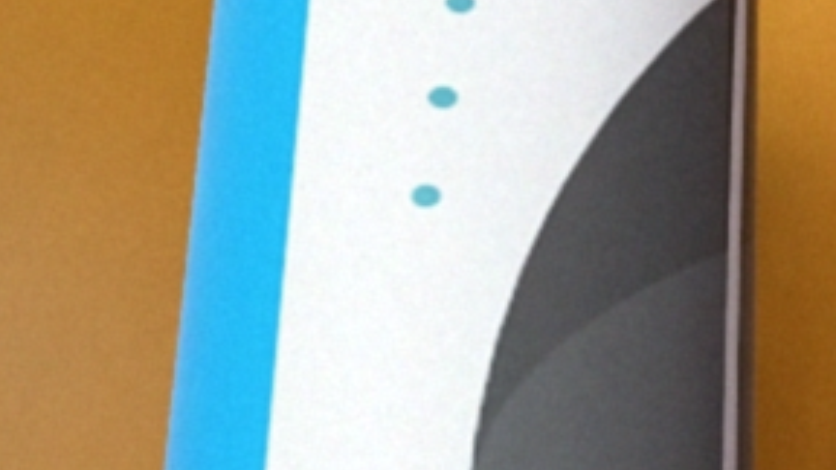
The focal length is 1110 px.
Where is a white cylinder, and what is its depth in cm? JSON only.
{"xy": [442, 358], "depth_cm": 7.2}
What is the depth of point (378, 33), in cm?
7.8
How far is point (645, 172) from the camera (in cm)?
7.8
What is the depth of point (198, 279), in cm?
8.6
